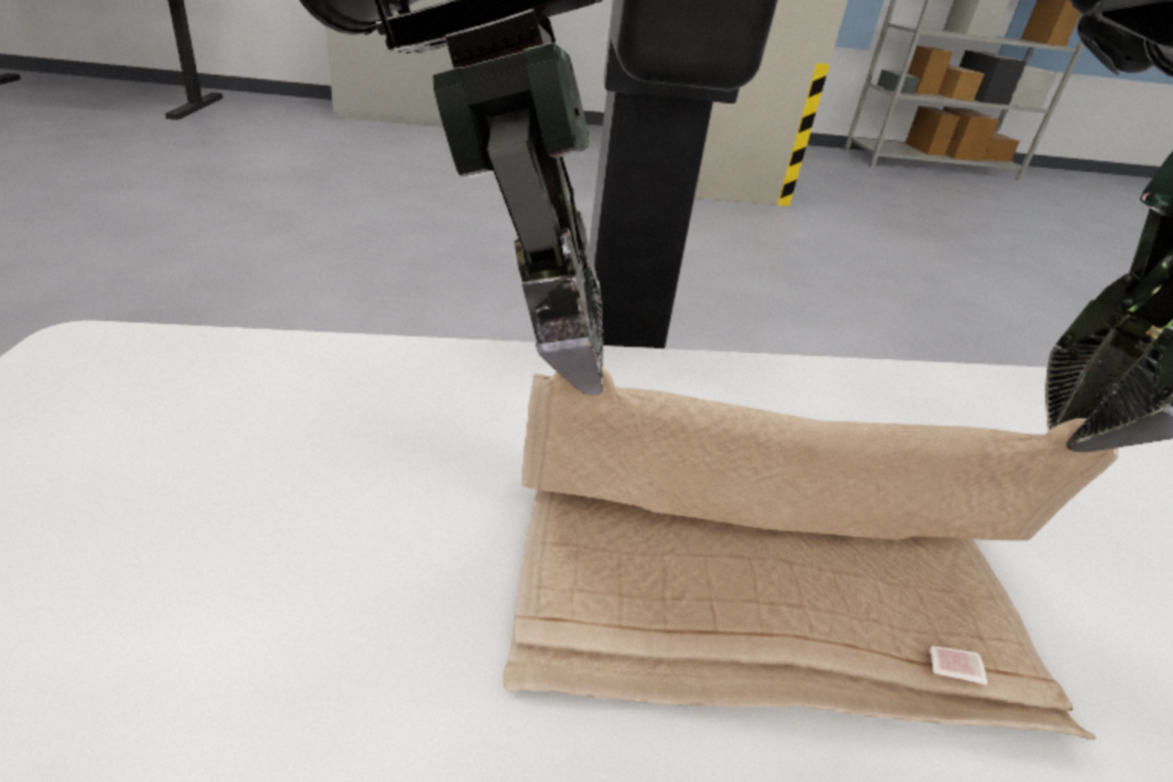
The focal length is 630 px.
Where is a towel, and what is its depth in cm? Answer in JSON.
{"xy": [659, 487], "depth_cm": 40.7}
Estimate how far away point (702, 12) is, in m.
0.714
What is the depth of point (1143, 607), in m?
0.446
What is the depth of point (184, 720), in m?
0.322
